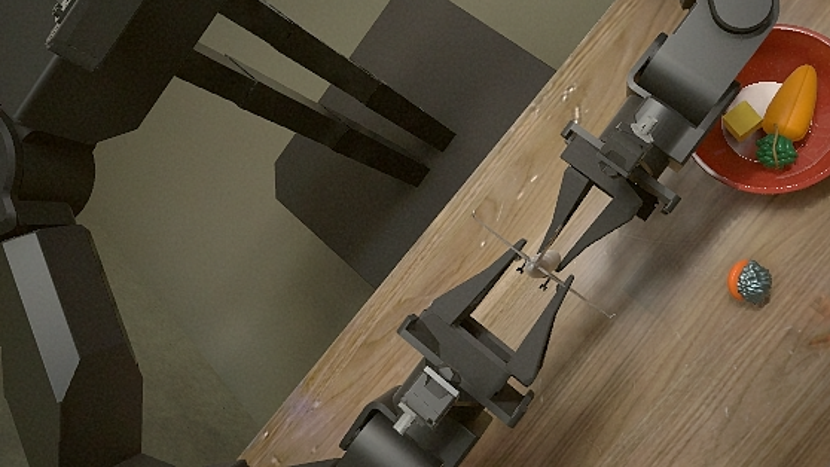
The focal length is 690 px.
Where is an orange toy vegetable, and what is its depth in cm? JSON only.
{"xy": [784, 122], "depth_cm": 65.0}
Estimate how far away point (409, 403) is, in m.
0.389
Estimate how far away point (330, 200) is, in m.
1.574
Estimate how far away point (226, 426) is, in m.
1.732
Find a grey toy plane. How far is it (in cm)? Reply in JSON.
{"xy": [534, 268], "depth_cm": 44.5}
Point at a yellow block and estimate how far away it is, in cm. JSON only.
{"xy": [742, 118], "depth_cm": 67.6}
